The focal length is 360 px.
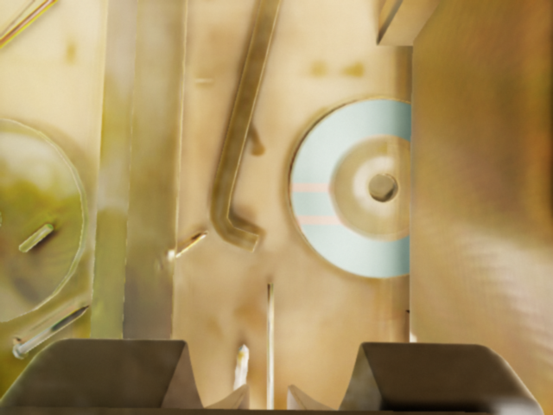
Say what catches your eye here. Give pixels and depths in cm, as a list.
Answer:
- thin metal rod (20, 352): 19.9 cm
- flat round disc (384, 234): 19.5 cm

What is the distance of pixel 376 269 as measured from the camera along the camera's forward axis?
19.5 cm

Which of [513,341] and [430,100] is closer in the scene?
[513,341]

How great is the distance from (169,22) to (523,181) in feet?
0.63

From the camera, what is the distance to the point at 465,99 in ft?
0.43

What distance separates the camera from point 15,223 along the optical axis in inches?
7.92

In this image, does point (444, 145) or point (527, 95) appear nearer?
point (527, 95)

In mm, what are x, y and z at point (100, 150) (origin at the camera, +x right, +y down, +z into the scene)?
(-101, -32, 203)

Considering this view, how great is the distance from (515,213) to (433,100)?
7.9 centimetres

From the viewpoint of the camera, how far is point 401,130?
0.642 ft

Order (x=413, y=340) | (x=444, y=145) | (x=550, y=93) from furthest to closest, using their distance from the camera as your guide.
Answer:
(x=413, y=340) > (x=444, y=145) > (x=550, y=93)

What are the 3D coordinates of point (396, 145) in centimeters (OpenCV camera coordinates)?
(6.6, -3.4, 19.5)

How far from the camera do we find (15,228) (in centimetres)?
20.1

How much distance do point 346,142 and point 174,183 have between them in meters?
0.10

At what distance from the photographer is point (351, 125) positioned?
19.7 cm

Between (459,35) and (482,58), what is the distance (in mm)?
24

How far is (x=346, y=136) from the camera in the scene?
0.645 ft

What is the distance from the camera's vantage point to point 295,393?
0.12 meters
